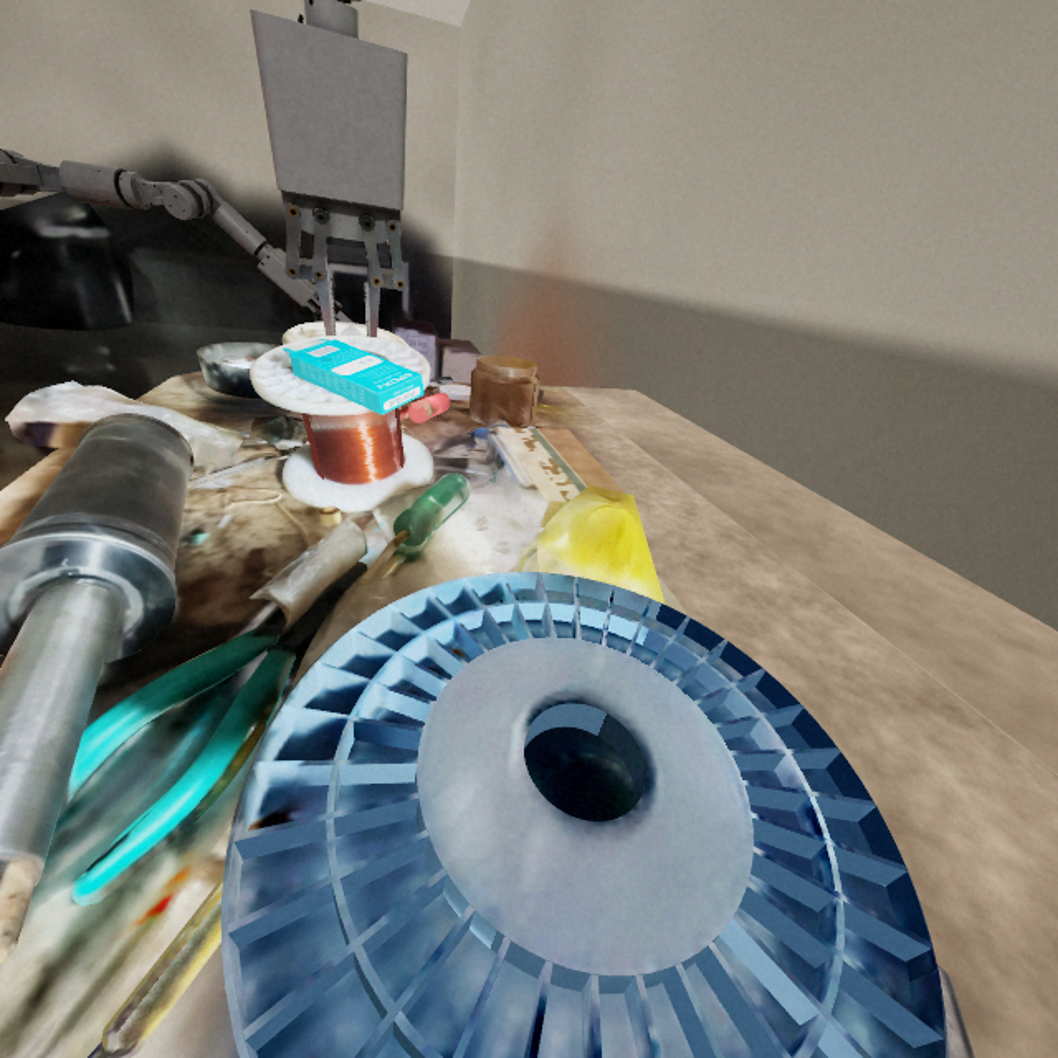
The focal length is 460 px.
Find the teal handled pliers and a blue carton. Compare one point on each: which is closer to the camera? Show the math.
Teal handled pliers: pixel (156, 700), depth ≈ 18.1 cm
Blue carton: pixel (346, 364), depth ≈ 31.9 cm
Compare the depths: 18.1 < 31.9
Closer to the camera: teal handled pliers
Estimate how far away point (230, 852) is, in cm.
7.5
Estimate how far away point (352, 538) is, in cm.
29.3
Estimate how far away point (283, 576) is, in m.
0.263
